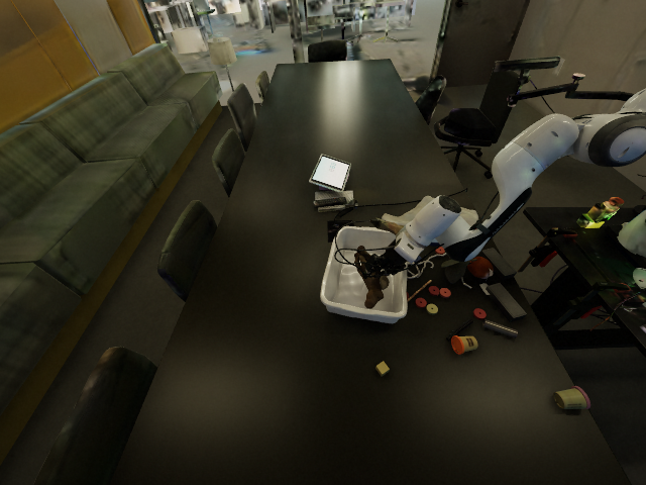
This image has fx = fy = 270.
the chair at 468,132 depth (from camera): 7.5 ft
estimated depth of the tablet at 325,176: 4.5 ft
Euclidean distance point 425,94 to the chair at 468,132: 1.9 ft
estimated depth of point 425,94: 6.6 ft
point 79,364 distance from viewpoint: 5.3 ft
